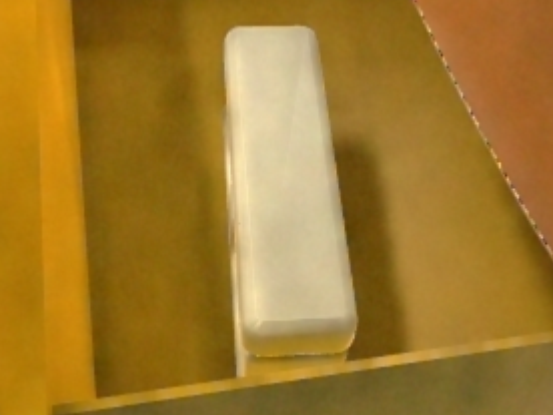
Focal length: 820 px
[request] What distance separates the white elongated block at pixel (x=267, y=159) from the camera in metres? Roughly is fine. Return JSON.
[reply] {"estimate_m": 0.22}
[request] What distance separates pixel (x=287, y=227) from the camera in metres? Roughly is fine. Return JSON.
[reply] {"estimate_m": 0.21}
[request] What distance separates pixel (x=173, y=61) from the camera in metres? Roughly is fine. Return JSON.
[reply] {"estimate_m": 0.29}
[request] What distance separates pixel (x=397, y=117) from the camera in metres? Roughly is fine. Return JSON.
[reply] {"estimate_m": 0.28}
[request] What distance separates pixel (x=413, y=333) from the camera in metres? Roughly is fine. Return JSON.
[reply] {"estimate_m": 0.23}
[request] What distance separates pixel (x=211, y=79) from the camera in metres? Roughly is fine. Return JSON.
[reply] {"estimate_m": 0.29}
